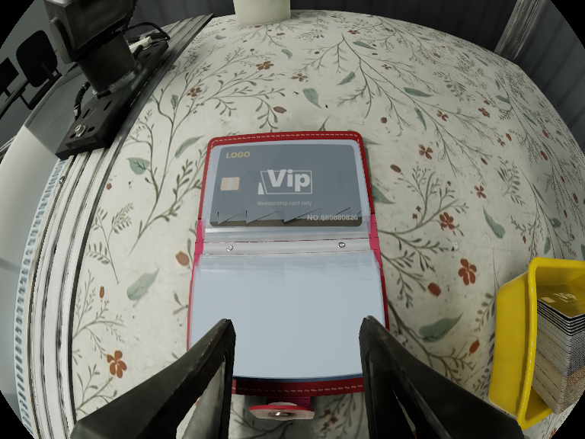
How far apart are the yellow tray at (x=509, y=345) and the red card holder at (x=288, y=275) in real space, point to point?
5.4in
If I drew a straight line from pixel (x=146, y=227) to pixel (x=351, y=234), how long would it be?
5.2in
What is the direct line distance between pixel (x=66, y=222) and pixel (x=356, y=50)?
14.2in
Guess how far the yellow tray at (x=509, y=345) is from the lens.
3.0in
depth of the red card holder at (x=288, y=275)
4.4in
